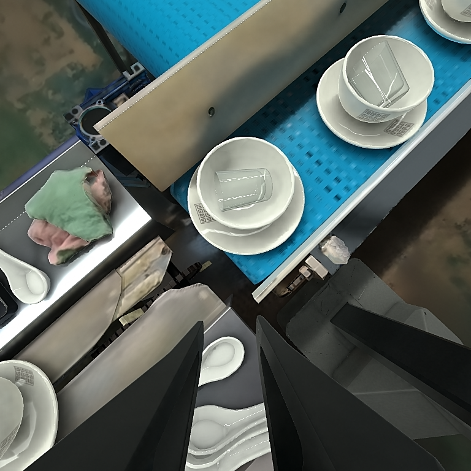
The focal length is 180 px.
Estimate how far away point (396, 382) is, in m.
0.607
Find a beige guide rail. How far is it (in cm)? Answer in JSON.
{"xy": [224, 67], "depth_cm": 18.7}
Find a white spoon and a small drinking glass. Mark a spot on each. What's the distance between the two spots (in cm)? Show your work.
White spoon: at (215, 369), depth ≈ 22.5 cm
Small drinking glass: at (253, 189), depth ≈ 20.5 cm
Offset in the image plane ≈ 22.5 cm
Depth offset = 22.5 - 20.5 = 2.0 cm
Straight-line distance = √(offset in the image plane² + depth offset²) = √(22.5² + 2.0²) = 22.6 cm
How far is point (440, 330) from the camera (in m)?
0.681
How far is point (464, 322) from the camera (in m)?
1.024
